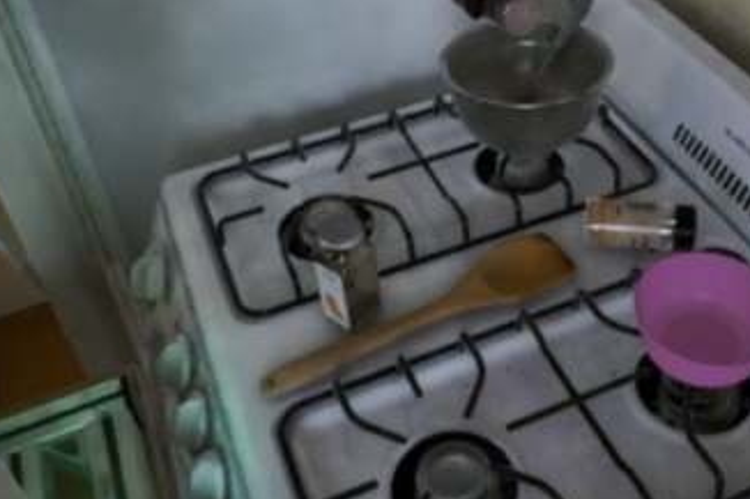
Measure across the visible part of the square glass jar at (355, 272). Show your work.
Real size: about 5.2 cm
Opposite edges: (317, 280), (376, 268)
Size in the image = sqrt((376 - 317)^2 + (280 - 268)^2) = 60 px
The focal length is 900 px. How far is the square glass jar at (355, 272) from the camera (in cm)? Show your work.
Depth = focal length * real size / size in the image = 900 * 5.2 / 60 = 78.0 cm
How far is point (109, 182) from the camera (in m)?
1.061
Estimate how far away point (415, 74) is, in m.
1.146
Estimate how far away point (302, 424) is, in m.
0.754
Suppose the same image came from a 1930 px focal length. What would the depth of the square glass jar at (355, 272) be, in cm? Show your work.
Depth = focal length * real size / size in the image = 1930 * 5.2 / 60 = 167.3 cm
